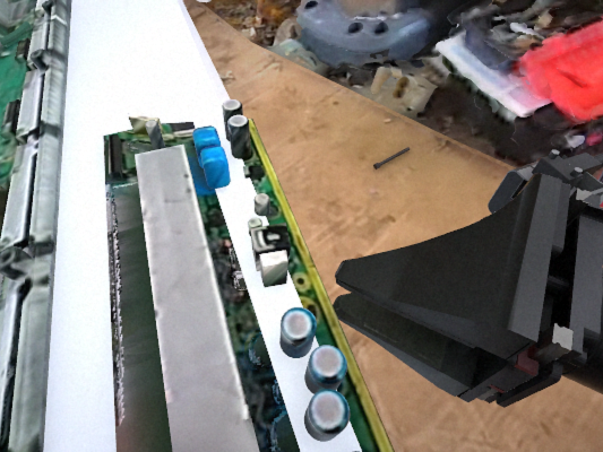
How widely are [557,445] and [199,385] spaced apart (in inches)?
16.97

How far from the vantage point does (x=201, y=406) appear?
0.133 meters

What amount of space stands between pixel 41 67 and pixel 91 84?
0.048 m

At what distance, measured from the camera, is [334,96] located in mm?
762

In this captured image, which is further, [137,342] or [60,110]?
[60,110]

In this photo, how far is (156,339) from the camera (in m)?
0.179

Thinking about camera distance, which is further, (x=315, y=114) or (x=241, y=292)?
(x=315, y=114)

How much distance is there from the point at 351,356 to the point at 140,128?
21.9cm

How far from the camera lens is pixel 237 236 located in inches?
8.65

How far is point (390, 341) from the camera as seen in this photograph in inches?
7.77

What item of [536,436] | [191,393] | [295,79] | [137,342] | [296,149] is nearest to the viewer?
[191,393]

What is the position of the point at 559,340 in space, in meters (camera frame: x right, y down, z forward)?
(0.099, 0.044, 0.145)

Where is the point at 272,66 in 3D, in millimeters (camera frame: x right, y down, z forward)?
(-72, -383, 856)

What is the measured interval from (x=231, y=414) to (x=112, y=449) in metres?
0.066

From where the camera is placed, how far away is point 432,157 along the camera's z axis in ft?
2.085

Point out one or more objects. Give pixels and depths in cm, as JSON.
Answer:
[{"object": "green circuit board", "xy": [189, 296], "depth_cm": 15.8}]

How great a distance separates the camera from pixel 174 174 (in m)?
0.201

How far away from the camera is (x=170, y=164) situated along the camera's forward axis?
0.206 m
